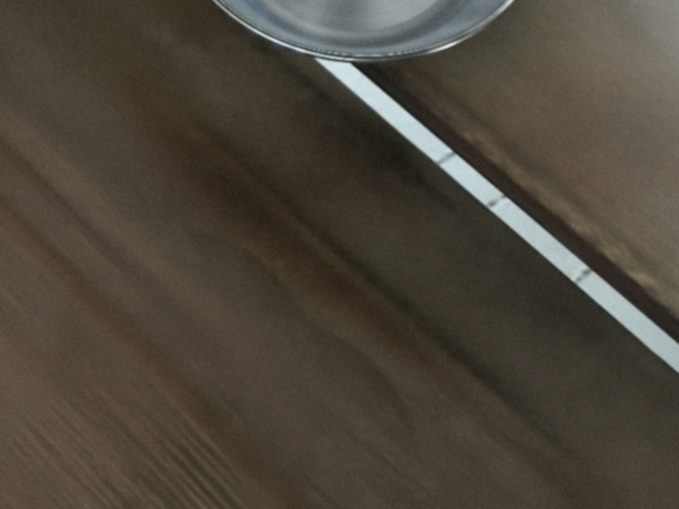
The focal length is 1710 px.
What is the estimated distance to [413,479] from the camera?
737 mm

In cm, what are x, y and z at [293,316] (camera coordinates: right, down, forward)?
(-2.1, 2.8, 76.8)

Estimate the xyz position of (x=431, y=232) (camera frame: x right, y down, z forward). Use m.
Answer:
(0.042, -0.010, 0.793)

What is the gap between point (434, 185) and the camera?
80.5cm

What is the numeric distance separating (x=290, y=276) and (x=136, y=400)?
0.301 ft

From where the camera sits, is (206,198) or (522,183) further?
(206,198)

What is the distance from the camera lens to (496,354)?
0.768m

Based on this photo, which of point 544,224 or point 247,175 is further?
point 247,175

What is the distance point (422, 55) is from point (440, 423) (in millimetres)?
210

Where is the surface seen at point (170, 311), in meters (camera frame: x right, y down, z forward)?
(-0.076, 0.026, 0.764)

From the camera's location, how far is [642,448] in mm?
753

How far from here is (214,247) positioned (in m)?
0.780

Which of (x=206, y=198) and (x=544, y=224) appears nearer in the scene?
(x=544, y=224)

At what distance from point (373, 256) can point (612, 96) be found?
0.153m

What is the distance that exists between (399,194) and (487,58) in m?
0.131

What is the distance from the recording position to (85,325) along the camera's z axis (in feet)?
2.484

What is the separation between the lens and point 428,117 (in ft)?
2.217

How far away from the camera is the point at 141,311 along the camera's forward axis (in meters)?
0.763

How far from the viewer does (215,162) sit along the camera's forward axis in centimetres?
80.1

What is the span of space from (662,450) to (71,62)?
330mm

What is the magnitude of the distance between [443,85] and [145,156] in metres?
0.182
